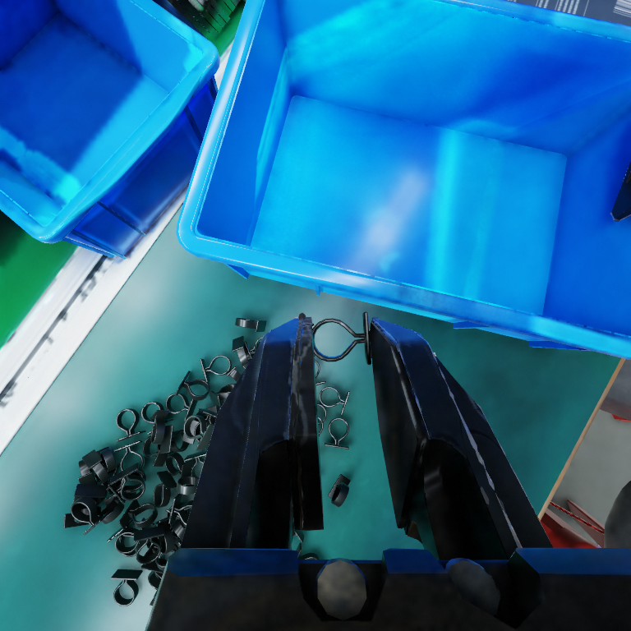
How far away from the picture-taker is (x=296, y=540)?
0.686ft

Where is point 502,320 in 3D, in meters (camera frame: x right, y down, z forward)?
(0.066, 0.002, 0.125)

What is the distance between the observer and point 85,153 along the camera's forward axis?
24.2 cm

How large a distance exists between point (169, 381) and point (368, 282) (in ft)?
0.51

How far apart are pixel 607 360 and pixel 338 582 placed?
0.877 feet

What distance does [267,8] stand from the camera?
14.7cm

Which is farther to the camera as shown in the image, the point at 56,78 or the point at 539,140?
the point at 56,78

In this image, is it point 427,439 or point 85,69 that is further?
point 85,69

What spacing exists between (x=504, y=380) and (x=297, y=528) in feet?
0.64

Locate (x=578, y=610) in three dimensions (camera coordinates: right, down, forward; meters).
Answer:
(0.016, 0.018, 0.022)

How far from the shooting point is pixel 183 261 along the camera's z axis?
0.758 feet

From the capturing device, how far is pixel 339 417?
21.4 cm

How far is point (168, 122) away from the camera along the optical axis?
0.572ft

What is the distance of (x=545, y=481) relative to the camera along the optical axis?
0.21 metres

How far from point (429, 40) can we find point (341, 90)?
5.2 centimetres

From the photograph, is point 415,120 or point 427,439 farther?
point 415,120

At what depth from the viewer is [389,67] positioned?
0.576ft

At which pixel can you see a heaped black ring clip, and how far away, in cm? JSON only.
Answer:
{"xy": [125, 521], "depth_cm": 19.9}
